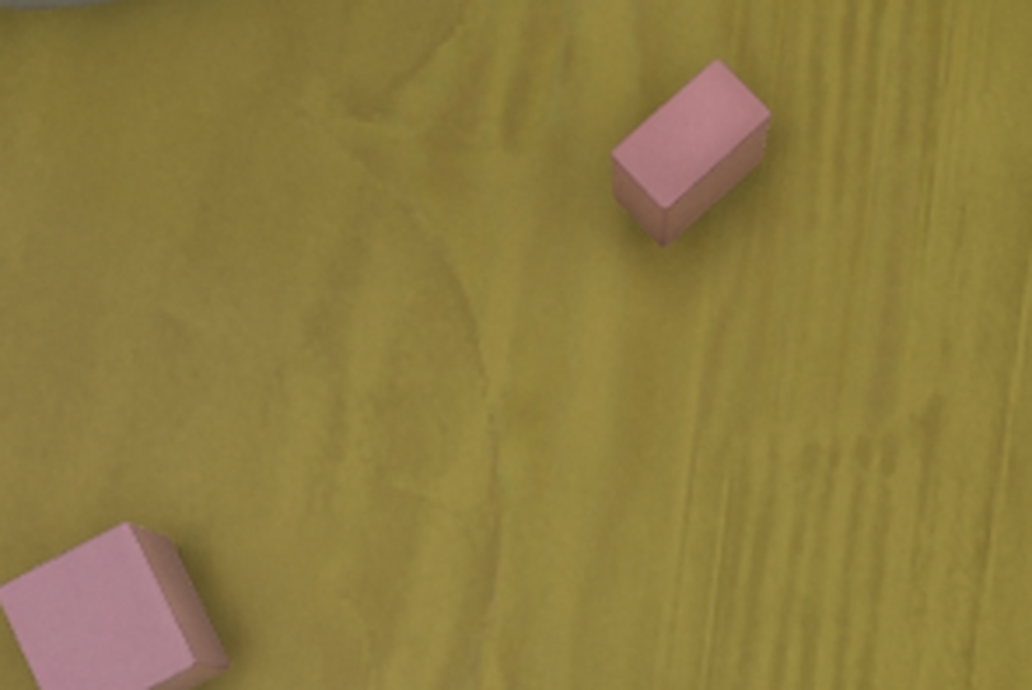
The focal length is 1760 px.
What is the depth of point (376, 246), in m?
0.357
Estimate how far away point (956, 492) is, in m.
0.346
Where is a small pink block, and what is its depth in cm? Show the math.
Pixel: (673, 138)
Endpoints: (625, 210), (754, 95)
Size in the image = √((754 − 625)² + (210 − 95)²) = 173 px
Actual size ≈ 3.5 cm
Distance = focal length × actual size ÷ size in the image = 1760 × 3.5 ÷ 173 = 35.6 cm
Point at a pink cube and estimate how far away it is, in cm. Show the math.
Pixel: (124, 611)
Endpoints: (31, 668), (192, 588)
Size in the image = √((192 − 31)² + (668 − 588)²) = 180 px
Actual size ≈ 3.5 cm
Distance = focal length × actual size ÷ size in the image = 1760 × 3.5 ÷ 180 = 34.2 cm
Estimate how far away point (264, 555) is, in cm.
34.7
